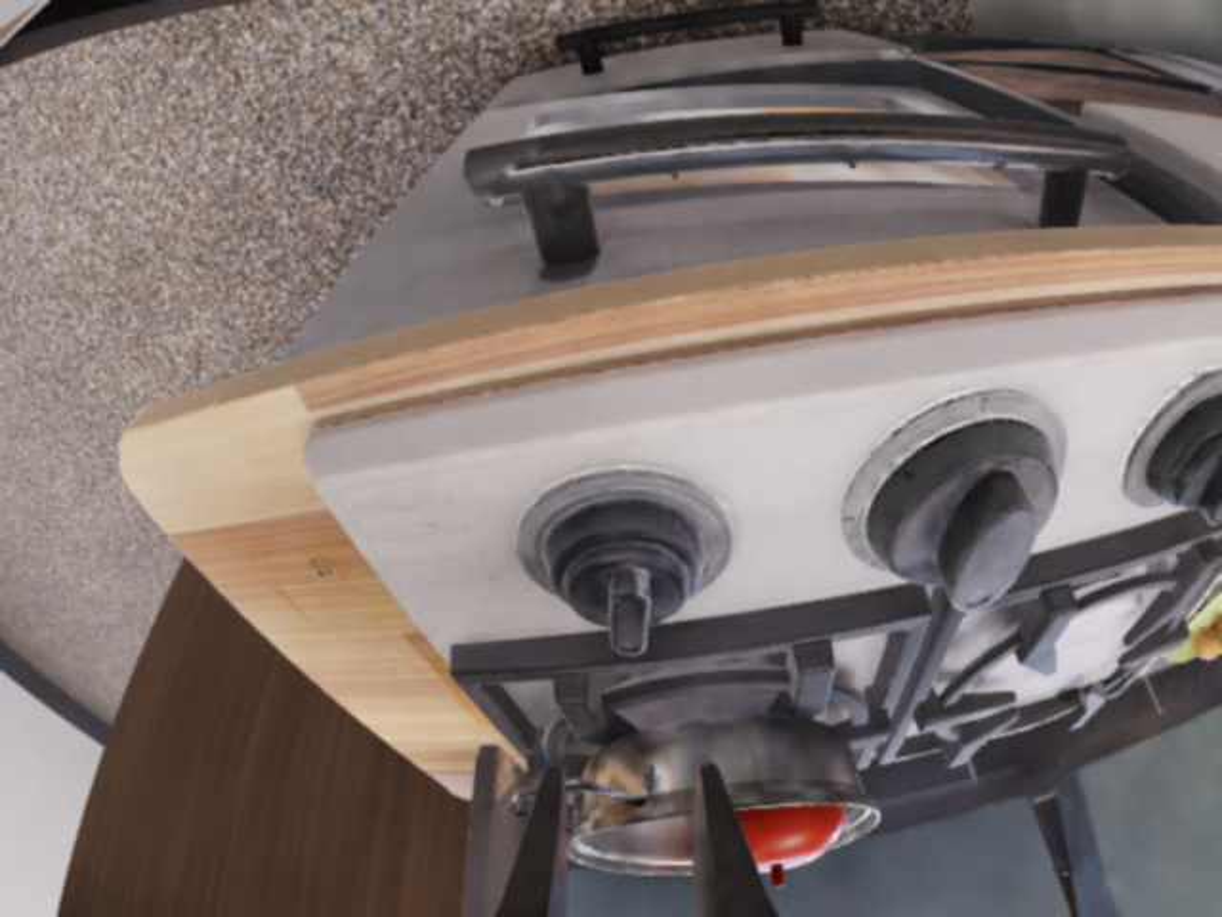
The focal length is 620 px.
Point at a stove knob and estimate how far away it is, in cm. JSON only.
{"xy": [590, 568], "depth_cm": 12.2}
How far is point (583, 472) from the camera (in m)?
0.12
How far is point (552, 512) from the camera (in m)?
0.13
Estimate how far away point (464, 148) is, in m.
0.29
